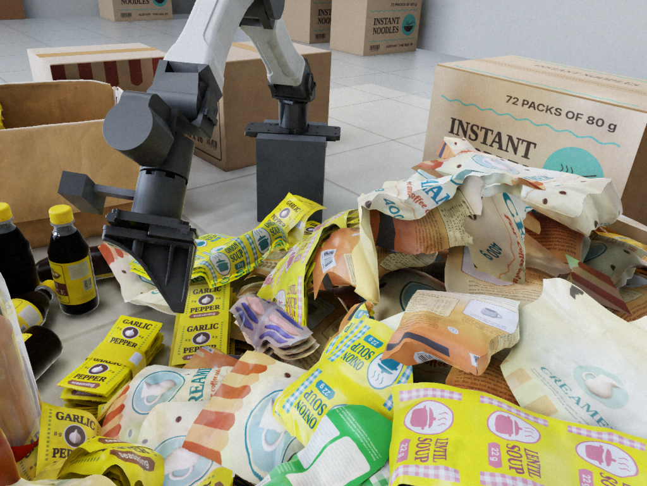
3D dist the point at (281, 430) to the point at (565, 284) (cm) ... 30
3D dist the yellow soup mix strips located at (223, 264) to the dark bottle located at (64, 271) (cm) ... 24
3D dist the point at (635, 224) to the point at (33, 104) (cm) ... 124
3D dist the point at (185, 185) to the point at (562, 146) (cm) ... 74
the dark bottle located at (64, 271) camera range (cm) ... 79
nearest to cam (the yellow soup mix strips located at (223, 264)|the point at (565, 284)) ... point at (565, 284)
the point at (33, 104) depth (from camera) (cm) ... 123
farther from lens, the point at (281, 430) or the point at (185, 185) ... point at (185, 185)
